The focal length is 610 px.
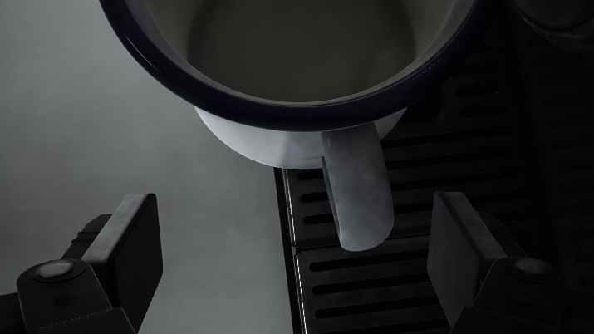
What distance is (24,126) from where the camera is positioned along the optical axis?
0.289 meters

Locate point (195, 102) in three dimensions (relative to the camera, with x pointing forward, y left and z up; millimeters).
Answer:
(124, 21, 13)

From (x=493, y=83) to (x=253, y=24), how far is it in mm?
85

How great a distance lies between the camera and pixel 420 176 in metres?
0.203

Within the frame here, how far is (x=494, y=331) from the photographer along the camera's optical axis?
7.8 cm

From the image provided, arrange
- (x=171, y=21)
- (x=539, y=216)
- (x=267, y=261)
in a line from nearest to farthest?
(x=171, y=21)
(x=539, y=216)
(x=267, y=261)

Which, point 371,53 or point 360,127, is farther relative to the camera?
point 371,53

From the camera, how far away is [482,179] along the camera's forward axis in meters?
0.217

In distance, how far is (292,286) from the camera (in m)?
0.198

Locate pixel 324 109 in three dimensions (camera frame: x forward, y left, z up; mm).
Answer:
(123, -6, 12)

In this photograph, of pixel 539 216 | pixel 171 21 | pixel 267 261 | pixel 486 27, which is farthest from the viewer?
pixel 267 261

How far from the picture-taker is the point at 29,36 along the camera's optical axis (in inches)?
11.73

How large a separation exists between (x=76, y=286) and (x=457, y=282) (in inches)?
2.88

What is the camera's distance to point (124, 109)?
0.952ft

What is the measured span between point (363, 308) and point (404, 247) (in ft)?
0.090

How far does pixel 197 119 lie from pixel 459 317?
223 millimetres

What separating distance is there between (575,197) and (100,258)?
13.6 cm

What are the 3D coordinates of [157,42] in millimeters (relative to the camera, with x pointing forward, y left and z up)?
(130, 30, 27)

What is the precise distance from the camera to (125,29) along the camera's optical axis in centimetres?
12.6

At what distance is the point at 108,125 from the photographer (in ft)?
0.948

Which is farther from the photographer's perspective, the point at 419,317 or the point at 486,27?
the point at 419,317

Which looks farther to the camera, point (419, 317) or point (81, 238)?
point (419, 317)

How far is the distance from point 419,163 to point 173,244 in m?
0.123
